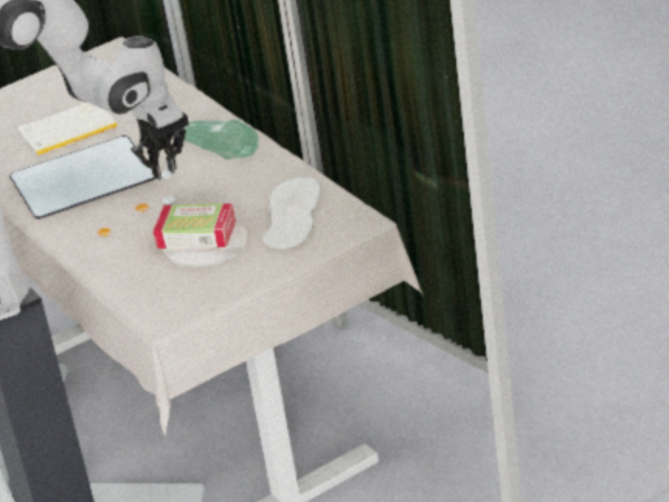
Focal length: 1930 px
**Question:** Seen from the camera, which is farther off, point (618, 219) or the white round plate located at (190, 255)? Tell me briefly.
**Answer:** That would be point (618, 219).

**Question:** What's the camera depth reading for the cream book located at (56, 135)? A rough figure will do. Tell me briefly.
**Answer:** Its depth is about 15 ft.

**Question:** How far into the scene is point (601, 398), counting from the camera? A rough figure will do. Tell me briefly.
**Answer:** Depth: 15 ft.

**Question:** What's the camera depth reading for the whiteboard located at (62, 185)? A rough figure will do. Tell me briefly.
**Answer:** 15 ft.

**Question:** Can you tell how far the green spray bottle located at (232, 134) is from the camera? A rough figure will do. Tell me briefly.
**Answer:** 14 ft.

**Question:** Camera distance of point (263, 111)? A rough figure will do. Tell me briefly.
**Answer:** 16 ft.

